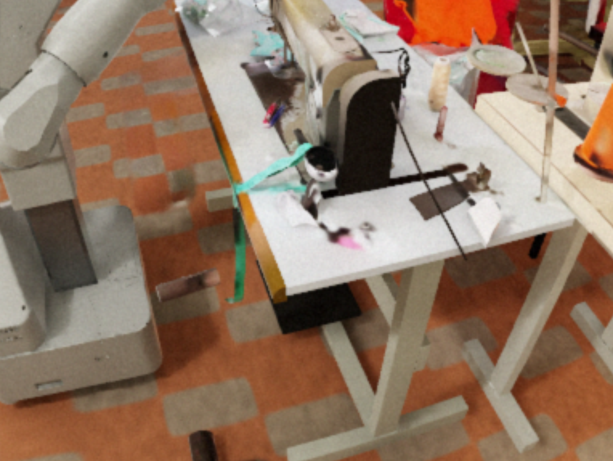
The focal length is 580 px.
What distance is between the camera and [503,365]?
1.42 metres

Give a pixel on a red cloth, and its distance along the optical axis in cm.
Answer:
(504, 24), 170.7 cm

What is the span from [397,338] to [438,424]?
1.611 ft

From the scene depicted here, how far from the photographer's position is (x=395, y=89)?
2.785ft

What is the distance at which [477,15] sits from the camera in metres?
1.65

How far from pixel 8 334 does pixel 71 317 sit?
183mm

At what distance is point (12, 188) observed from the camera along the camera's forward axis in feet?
3.86

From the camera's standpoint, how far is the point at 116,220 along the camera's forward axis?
1653mm

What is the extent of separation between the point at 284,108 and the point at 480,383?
94.1cm

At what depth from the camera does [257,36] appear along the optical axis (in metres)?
1.38

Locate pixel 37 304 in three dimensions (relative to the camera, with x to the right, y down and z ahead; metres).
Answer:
(-0.661, 0.184, 1.322)

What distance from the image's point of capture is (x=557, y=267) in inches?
44.75

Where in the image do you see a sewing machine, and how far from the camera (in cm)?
[324,52], 88.4 cm

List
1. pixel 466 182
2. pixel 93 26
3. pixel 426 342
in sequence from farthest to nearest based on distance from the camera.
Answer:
pixel 426 342, pixel 466 182, pixel 93 26

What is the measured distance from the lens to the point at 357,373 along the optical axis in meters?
1.52

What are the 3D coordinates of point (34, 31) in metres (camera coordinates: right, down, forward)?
(-0.512, -0.370, 0.967)

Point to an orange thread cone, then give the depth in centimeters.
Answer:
[610,129], 75.8 centimeters

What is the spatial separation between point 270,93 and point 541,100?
574mm

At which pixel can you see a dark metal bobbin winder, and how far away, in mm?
(456,190), 975 mm

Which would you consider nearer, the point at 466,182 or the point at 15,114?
the point at 15,114

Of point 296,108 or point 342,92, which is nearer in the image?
point 342,92
